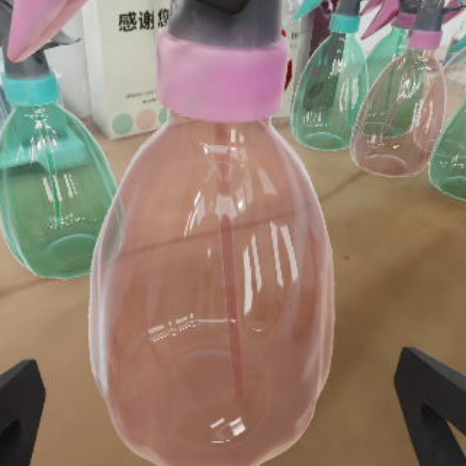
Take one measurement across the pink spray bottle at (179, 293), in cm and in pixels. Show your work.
Actual size ≈ 7.1 cm
Edges: (90, 289), (333, 301)
Size in pixels = √((333 - 90)² + (301 - 289)²) = 243 px
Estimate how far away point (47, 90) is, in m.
0.246
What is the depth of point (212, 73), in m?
0.083
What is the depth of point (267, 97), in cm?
9.0
